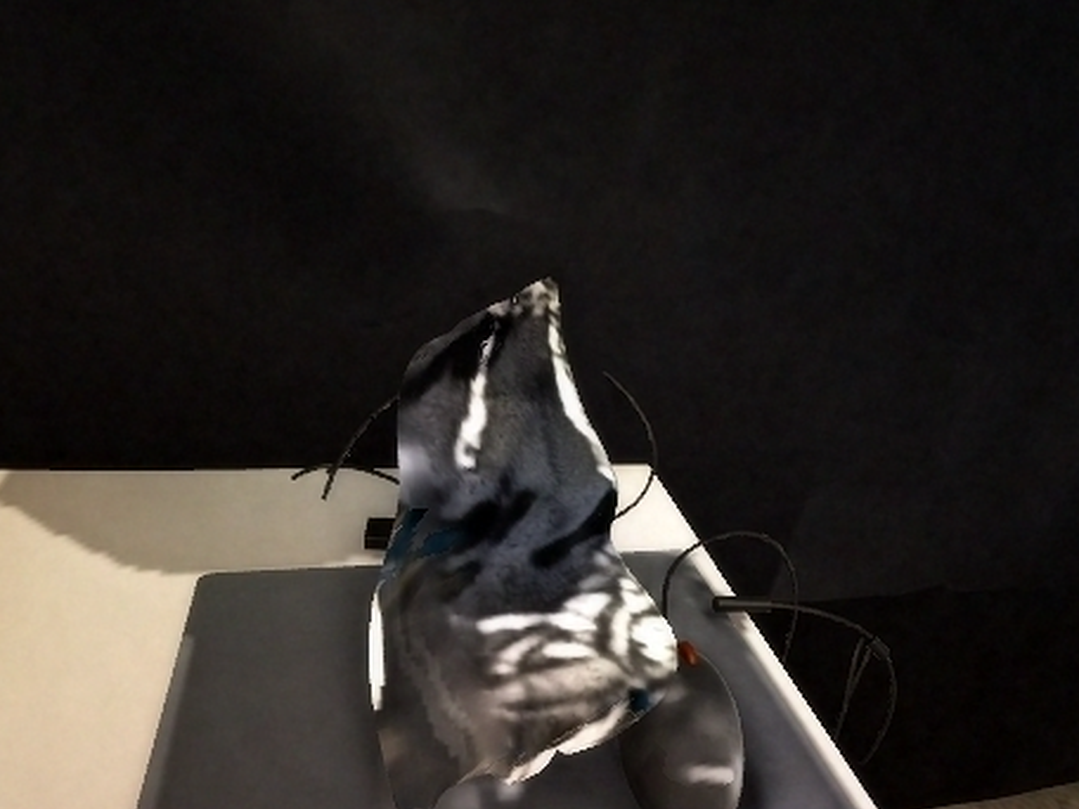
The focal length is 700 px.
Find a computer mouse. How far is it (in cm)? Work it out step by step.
Location: (673, 762)
Endpoints: (643, 715), (742, 780)
Size in the image = sqrt((742 - 643)**2 + (780 - 715)**2) = 118 px
Physical size ~ 5.2 cm
Depth = focal length * physical size / size in the image = 700 * 5.2 / 118 = 30.8 cm
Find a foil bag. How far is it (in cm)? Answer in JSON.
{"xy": [531, 611], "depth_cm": 35.0}
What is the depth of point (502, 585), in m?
0.35
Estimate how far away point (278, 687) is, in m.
0.35
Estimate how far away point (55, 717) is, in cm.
32.2
